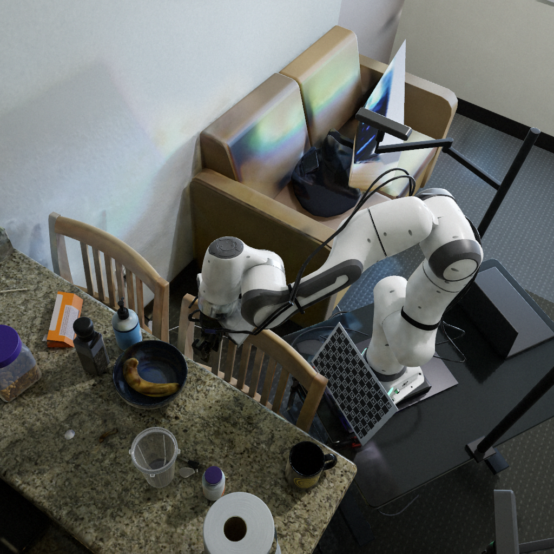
- Give the depth of the wooden chair near column 62, row 266 relative to the camera. Use feet.
= 6.1
- Along the viewing direction, how far away is the clear plastic container near column 161, row 454 (feet)?
= 4.3
- From where this photo was taken, how far away is pixel column 525, row 140 (feet)?
= 5.2
- What distance separates the ripe banana near column 157, row 389 from the camera (feet)?
= 4.6
- Is pixel column 473, row 402 nearer to the camera than the black pepper mill near column 93, row 352, or the other way round?
= black pepper mill near column 93, row 352
- Is pixel column 530, row 503 farther from the camera than pixel column 472, row 292?
= yes
- From the camera, how far is pixel column 227, row 358 (feet)?
= 5.5
- Compared with pixel column 455, row 331, is pixel column 298, row 265 farther from the camera?
= yes
